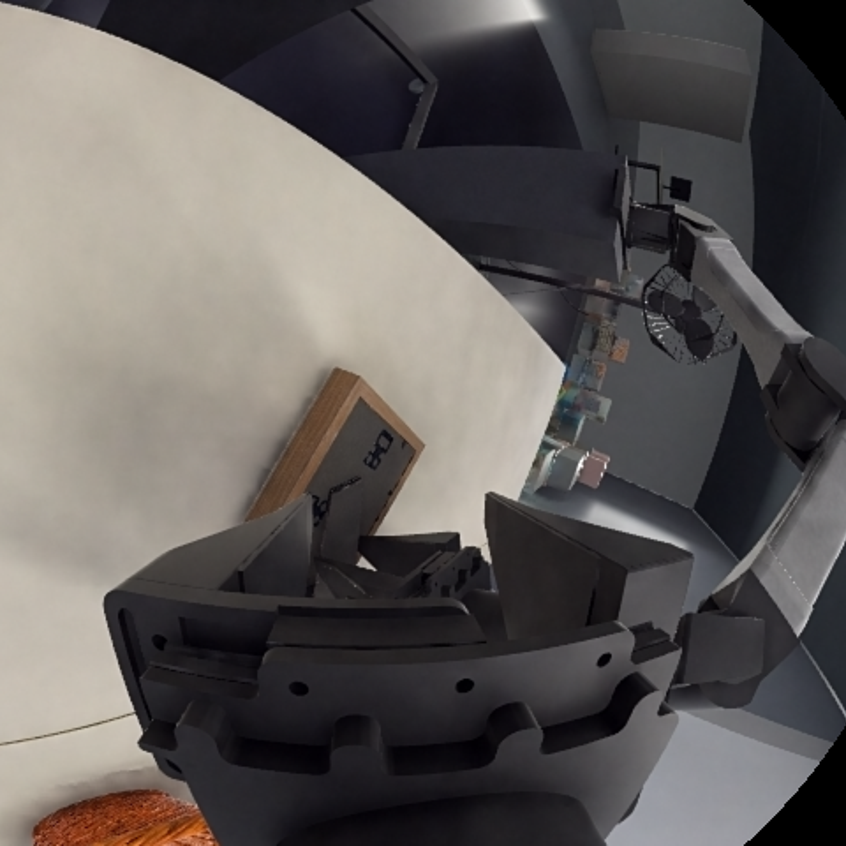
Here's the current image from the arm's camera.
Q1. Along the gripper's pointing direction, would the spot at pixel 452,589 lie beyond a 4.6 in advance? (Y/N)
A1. N

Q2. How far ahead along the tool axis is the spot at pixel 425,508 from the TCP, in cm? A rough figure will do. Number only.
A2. 31

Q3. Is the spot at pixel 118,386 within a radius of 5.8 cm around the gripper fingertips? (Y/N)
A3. N

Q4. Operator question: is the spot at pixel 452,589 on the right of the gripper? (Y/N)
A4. Y

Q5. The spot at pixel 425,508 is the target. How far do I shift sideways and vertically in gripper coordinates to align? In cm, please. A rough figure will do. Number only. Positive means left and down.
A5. [-6, 8]

